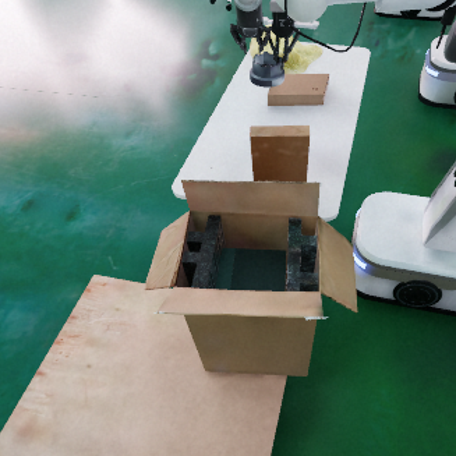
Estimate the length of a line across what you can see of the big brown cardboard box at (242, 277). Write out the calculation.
True span: about 61.8 cm
Edges: (148, 275), (355, 280)
Apparent span = sqrt((355 - 148)^2 + (280 - 275)^2) = 207 px
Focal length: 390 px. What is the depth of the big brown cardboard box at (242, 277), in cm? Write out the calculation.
Distance = focal length * true span / apparent span = 390 * 61.8 / 207 = 116.4 cm
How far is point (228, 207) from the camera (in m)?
1.186
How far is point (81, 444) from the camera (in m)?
1.400
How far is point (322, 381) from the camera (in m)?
1.683
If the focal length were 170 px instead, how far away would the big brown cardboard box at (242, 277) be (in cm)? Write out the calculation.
Distance = focal length * true span / apparent span = 170 * 61.8 / 207 = 50.8 cm
